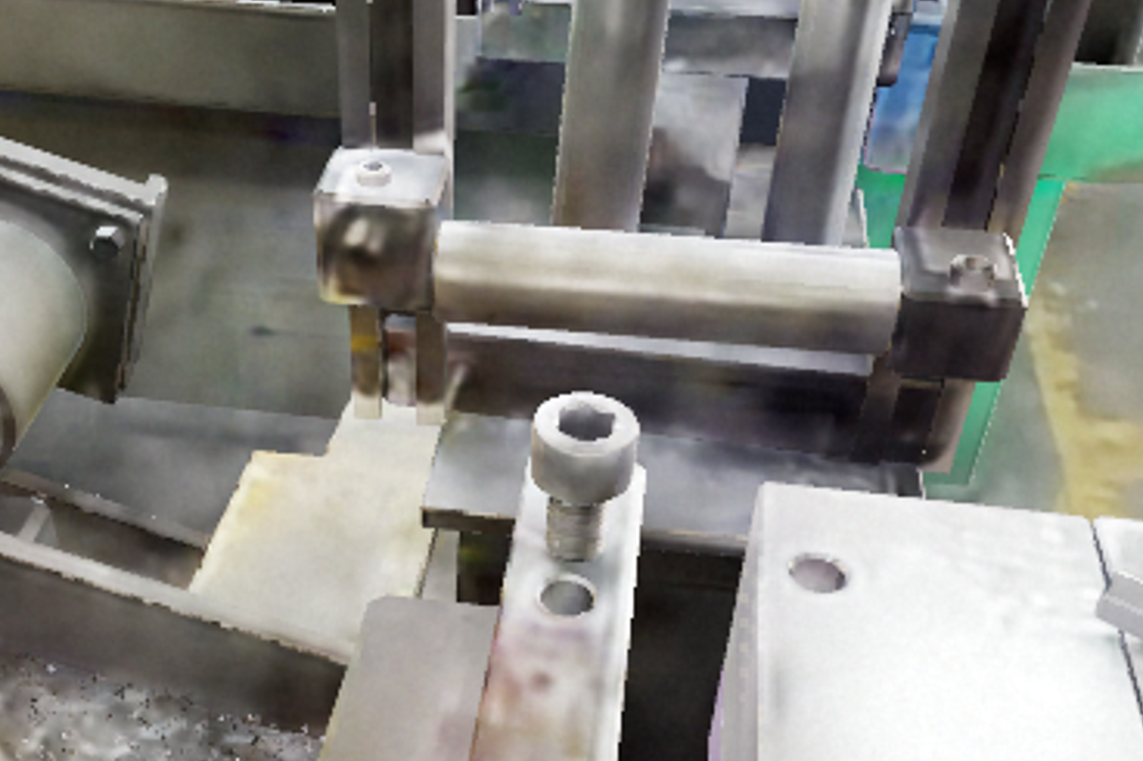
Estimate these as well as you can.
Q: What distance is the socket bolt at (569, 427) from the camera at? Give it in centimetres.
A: 21.9 cm
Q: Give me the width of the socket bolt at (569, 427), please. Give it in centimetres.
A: 1.5 cm
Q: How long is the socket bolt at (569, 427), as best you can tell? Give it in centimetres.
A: 2.7 cm
